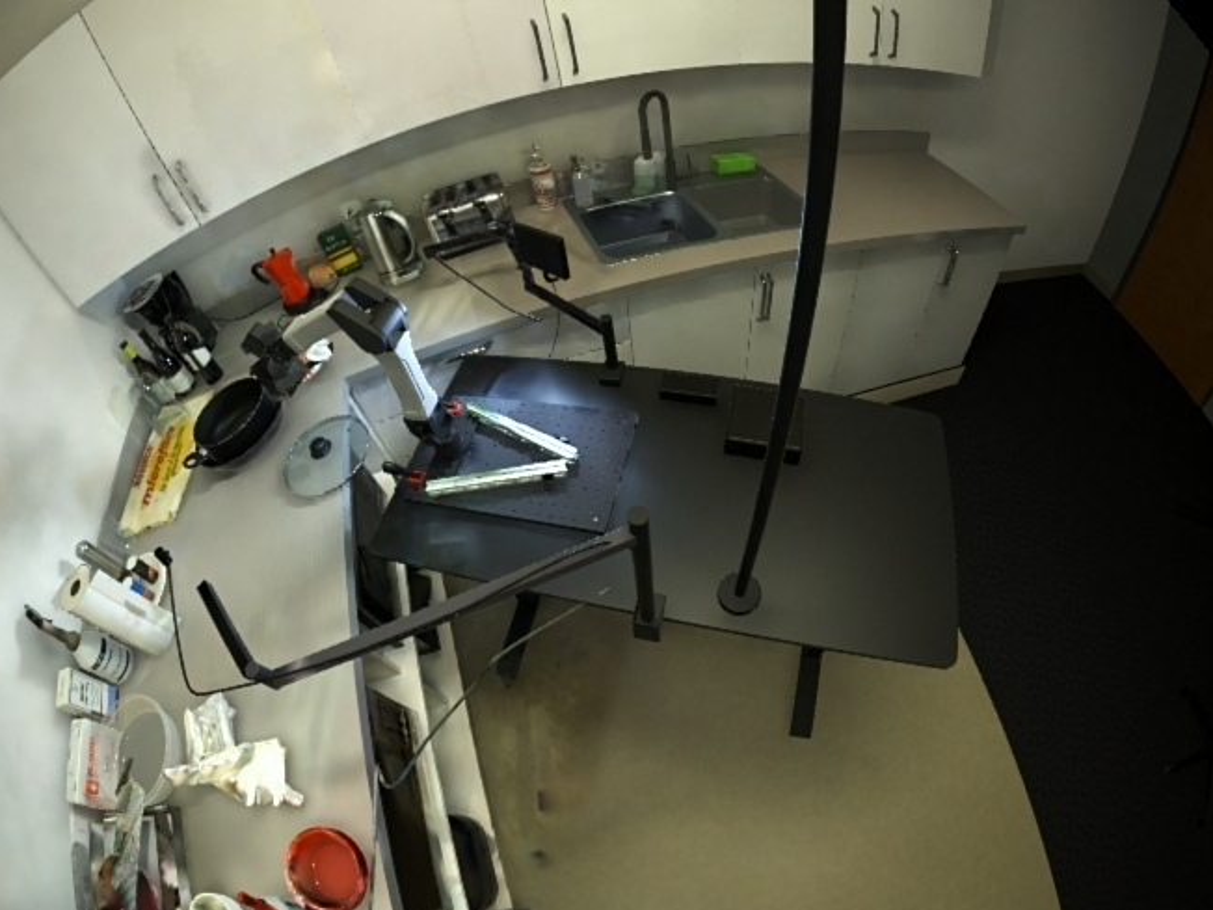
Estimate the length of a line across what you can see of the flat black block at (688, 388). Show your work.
Real span ≈ 12.8 cm
Edges: (660, 385), (717, 392)
Span in pixels = √((717 − 660)² + (392 − 385)²) = 57 px
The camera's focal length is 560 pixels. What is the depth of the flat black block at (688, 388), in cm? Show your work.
Distance = focal length × real span ÷ span in pixels = 560 × 12.8 ÷ 57 = 125.8 cm
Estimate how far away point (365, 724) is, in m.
0.96
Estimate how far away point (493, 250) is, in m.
1.62
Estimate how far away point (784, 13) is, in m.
1.00
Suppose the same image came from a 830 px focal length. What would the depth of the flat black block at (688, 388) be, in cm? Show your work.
Distance = focal length × real span ÷ span in pixels = 830 × 12.8 ÷ 57 = 186.4 cm
